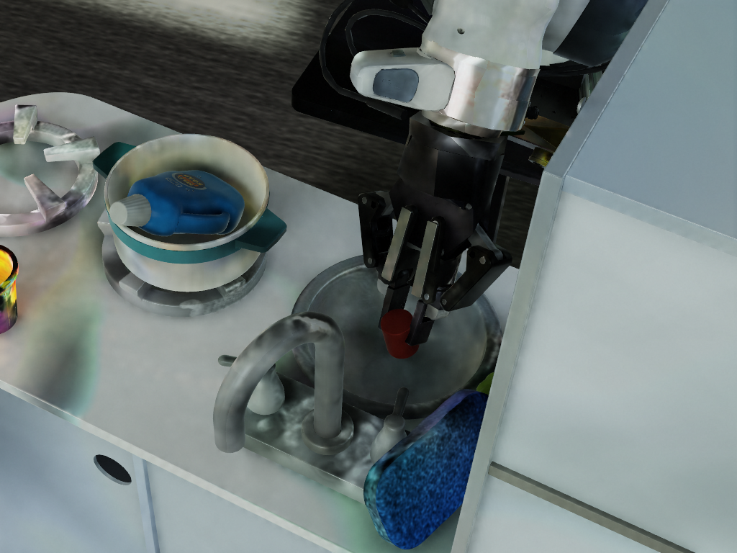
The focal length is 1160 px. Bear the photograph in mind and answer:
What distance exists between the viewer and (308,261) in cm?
95.5

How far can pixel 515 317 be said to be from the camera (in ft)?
1.811

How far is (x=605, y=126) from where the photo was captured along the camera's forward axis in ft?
1.666

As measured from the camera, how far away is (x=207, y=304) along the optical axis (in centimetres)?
90.3

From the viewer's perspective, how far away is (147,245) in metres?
0.844

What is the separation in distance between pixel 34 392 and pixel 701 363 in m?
0.513

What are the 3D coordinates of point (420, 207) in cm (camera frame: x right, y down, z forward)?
(3.9, -5.1, 86.9)

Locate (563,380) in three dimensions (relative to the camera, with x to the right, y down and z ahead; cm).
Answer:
(9.7, 5.2, 57.7)

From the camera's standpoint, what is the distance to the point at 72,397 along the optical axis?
0.848m

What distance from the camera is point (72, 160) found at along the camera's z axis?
1017 mm

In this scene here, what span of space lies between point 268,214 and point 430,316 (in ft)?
0.474

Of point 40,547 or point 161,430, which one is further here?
point 40,547

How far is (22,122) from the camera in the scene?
1007mm

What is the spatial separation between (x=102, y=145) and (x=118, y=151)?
130 millimetres

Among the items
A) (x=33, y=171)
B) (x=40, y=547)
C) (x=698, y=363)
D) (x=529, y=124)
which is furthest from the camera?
(x=40, y=547)

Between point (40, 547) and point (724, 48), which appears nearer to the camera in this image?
point (724, 48)

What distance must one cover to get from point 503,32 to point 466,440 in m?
0.280
